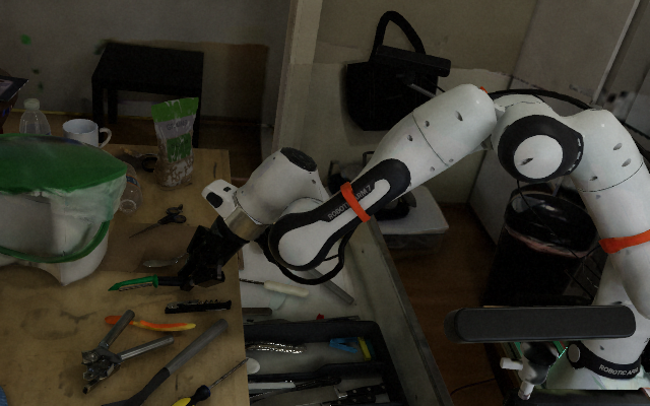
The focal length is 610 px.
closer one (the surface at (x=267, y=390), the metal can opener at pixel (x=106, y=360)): metal can opener at pixel (x=106, y=360)
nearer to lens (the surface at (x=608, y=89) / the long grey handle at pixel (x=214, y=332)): long grey handle at pixel (x=214, y=332)
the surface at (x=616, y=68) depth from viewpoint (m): 2.35
